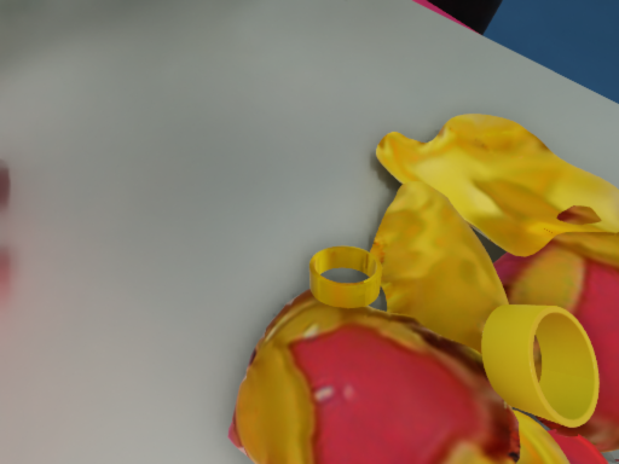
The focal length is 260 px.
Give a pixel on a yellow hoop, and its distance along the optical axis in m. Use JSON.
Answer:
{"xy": [343, 299], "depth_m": 0.081}

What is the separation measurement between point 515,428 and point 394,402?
29mm

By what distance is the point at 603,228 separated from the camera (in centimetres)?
7.9

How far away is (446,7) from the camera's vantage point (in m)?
0.36

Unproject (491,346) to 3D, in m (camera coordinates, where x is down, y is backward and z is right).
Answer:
(0.028, -0.064, 0.044)

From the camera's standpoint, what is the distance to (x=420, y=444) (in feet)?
0.20

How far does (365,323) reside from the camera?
77 mm

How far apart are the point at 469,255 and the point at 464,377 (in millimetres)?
37

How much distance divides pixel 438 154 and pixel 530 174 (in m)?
0.03

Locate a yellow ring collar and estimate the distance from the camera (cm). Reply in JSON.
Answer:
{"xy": [505, 332], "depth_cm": 6.2}

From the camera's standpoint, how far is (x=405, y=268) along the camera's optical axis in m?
0.10

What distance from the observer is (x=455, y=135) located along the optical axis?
0.11m

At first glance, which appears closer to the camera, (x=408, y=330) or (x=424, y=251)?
(x=408, y=330)

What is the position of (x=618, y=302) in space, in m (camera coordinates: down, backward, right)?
(0.019, -0.071, 0.085)

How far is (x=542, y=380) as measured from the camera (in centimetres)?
7.1

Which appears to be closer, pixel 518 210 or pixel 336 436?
pixel 336 436

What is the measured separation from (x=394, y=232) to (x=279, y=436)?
0.07 metres

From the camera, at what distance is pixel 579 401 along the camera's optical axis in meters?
0.06

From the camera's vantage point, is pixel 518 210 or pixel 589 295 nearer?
pixel 589 295
